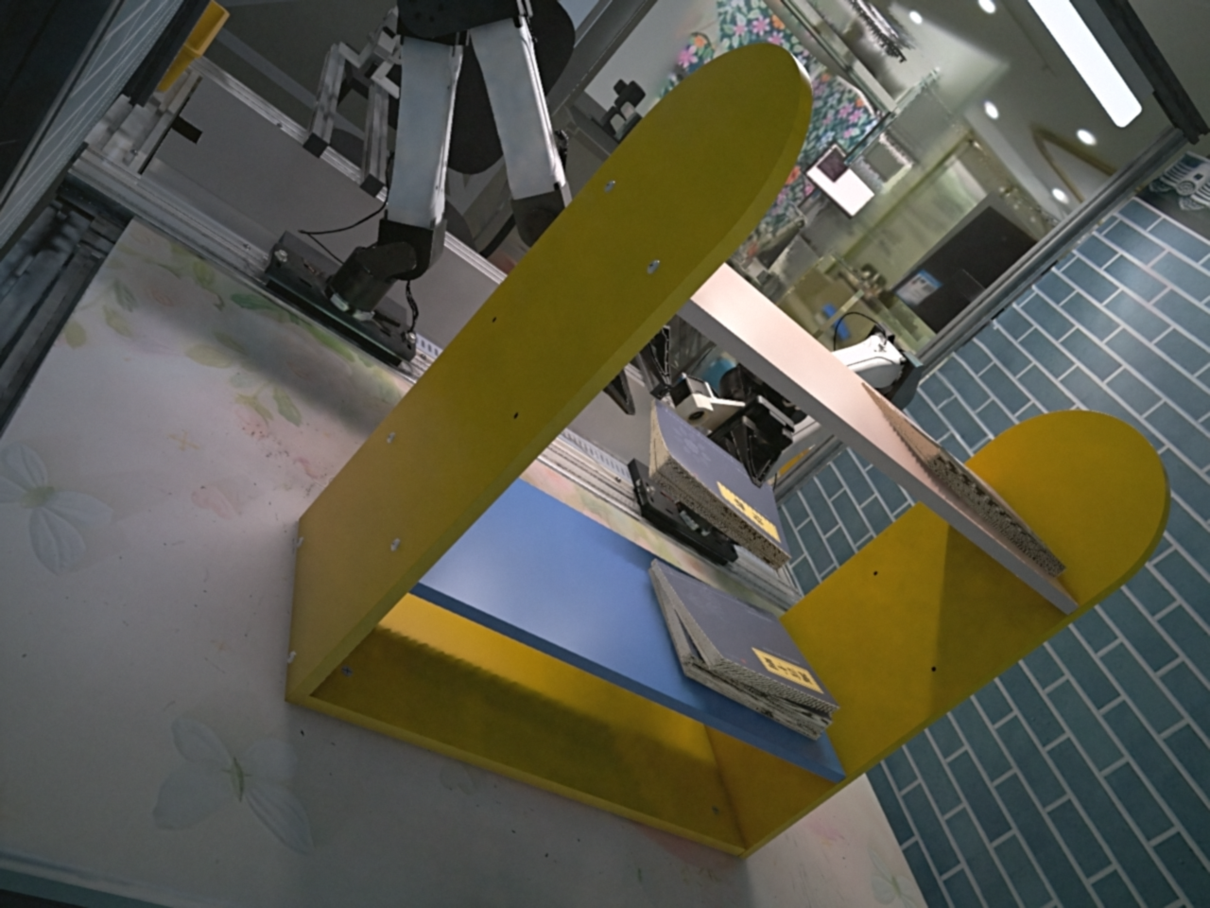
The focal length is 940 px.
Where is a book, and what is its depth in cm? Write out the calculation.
Pixel: (728, 508)
Endpoints: (650, 436), (785, 539)
Apparent size = √((785 - 650)² + (539 - 436)²) = 170 px
Actual size ≈ 18.9 cm
Depth = focal length · actual size / apparent size = 940 · 18.9 / 170 = 104.5 cm
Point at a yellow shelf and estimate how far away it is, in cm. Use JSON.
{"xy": [489, 677], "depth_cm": 83.9}
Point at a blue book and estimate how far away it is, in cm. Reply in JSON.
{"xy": [688, 651], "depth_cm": 80.2}
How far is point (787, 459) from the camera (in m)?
1.401
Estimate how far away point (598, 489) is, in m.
1.350
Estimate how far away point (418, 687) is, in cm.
76.4
